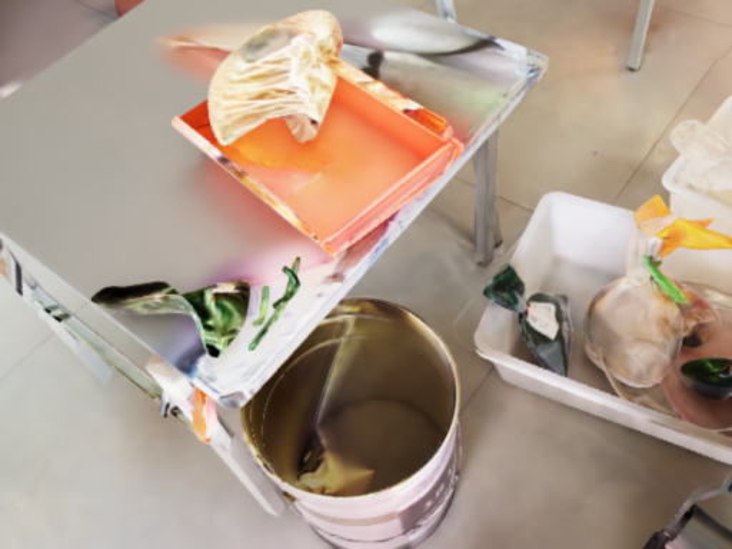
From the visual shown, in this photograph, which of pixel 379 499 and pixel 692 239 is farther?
pixel 692 239

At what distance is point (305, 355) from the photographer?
42.85 inches

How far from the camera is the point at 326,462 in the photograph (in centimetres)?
120.3

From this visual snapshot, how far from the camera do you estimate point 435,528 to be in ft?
3.66

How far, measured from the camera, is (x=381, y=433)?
1221 millimetres

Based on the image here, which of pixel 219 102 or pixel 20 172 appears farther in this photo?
pixel 20 172

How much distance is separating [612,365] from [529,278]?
8.72 inches

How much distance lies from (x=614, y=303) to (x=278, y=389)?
58.1 centimetres

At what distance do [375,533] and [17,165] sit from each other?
73.0cm

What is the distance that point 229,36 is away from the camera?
1.08 metres

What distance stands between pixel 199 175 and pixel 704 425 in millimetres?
887

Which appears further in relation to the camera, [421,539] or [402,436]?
[402,436]

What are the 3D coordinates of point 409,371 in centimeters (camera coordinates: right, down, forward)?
(7.2, 15.9, 113.0)

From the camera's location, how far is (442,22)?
3.389 ft

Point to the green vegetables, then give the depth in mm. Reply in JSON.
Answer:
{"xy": [213, 316], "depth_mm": 724}

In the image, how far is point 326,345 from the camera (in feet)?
3.60

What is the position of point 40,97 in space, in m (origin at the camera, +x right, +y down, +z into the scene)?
(-0.497, -0.270, 1.045)

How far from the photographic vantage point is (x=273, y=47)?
85.0 centimetres
